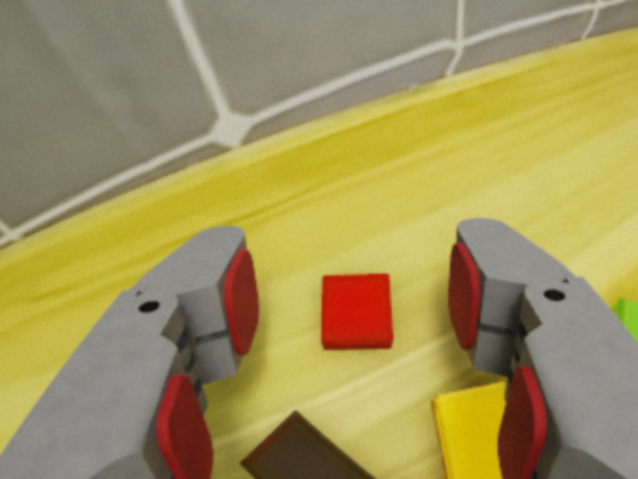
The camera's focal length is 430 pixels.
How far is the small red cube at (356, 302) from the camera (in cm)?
18.1
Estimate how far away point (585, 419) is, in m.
0.06
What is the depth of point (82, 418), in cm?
6.3
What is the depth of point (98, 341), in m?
0.09
